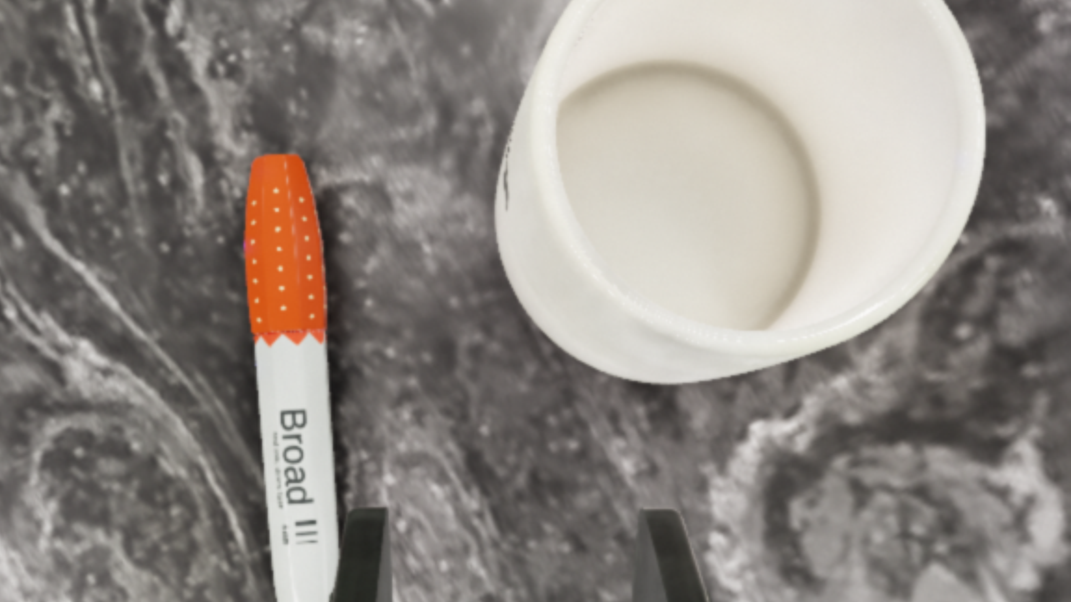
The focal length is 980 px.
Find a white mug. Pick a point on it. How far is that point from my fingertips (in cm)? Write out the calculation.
Where the fingertips would meet: at (513, 545), depth ≈ 17.1 cm
White mug: at (647, 160), depth ≈ 28.8 cm
Ahead = object depth − fingertip depth = 28.8 − 17.1 = 11.7 cm
Right of the fingertips ≈ 4.4 cm
Down from the fingertips ≈ -9.1 cm
Total distance = √(ahead² + right² + down²) = √(11.7² + 4.4² + (-9.1)²) = 15.5 cm
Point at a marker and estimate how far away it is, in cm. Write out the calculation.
Location: (285, 428)
Opposite edges: (266, 480), (334, 475)
Apparent size = √((334 − 266)² + (480 − 475)²) = 68 px
Actual size ≈ 2.0 cm
Depth = focal length × actual size / apparent size = 980 × 2.0 / 68 = 28.8 cm
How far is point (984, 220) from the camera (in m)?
0.293
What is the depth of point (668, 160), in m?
0.288
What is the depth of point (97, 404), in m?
0.294
